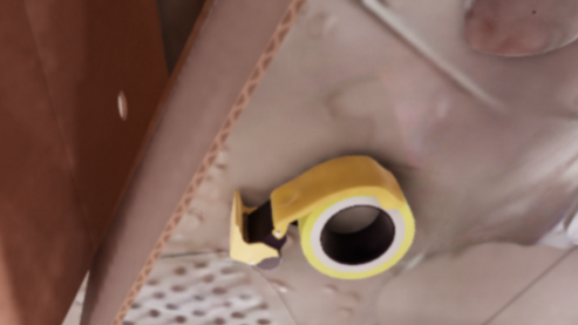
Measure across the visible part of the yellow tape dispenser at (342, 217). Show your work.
True size: about 16.8 cm
Edges: (231, 217), (413, 217)
Apparent size = 413 - 231 = 182 px
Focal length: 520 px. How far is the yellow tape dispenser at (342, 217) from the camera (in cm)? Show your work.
Depth = focal length * true size / apparent size = 520 * 16.8 / 182 = 48.0 cm
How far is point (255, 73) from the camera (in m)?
0.120
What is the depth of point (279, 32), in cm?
11.4
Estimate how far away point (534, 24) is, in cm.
41.3
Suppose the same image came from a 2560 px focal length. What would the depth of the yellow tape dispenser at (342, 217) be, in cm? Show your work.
Depth = focal length * true size / apparent size = 2560 * 16.8 / 182 = 236.3 cm
